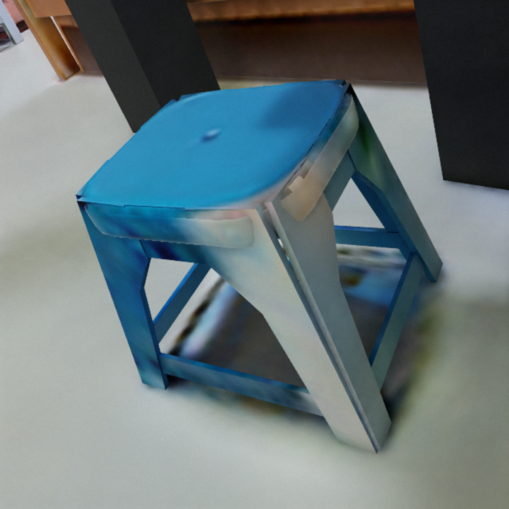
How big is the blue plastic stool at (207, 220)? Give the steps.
Actual size ≈ 32.1 cm
Edges: (85, 183), (418, 284)
Size in the image = sqrt((418 - 85)^2 + (284 - 183)^2) = 348 px
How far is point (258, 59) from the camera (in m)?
1.157
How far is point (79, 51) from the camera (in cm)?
159.3
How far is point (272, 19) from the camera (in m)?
1.063
